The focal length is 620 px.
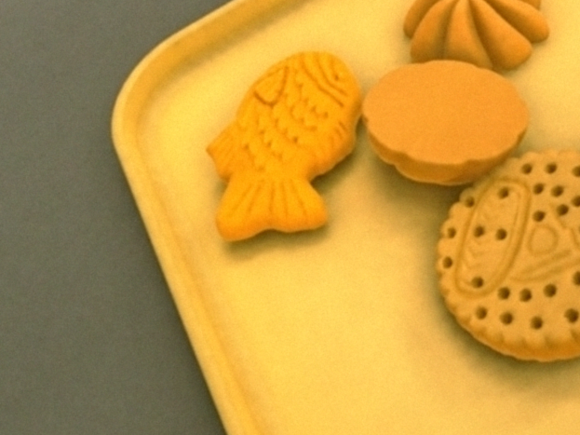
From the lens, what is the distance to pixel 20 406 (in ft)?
0.597

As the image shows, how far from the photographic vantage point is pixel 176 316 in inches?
7.06

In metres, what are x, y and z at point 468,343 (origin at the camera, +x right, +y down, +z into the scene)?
(0.042, 0.029, 0.144)

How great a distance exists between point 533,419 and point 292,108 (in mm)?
101

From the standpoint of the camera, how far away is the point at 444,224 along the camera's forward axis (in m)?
0.148

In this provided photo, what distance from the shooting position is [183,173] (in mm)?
200

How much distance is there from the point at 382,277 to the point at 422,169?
0.102 ft

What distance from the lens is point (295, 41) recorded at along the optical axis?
21.4 cm

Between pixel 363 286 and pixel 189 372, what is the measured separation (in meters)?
0.052

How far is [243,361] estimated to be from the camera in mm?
160

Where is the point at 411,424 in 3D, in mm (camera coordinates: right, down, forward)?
(28, 46, 139)

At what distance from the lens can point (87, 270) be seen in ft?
0.651

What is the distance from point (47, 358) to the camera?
18.7 cm

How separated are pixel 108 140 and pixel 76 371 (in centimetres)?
8.3
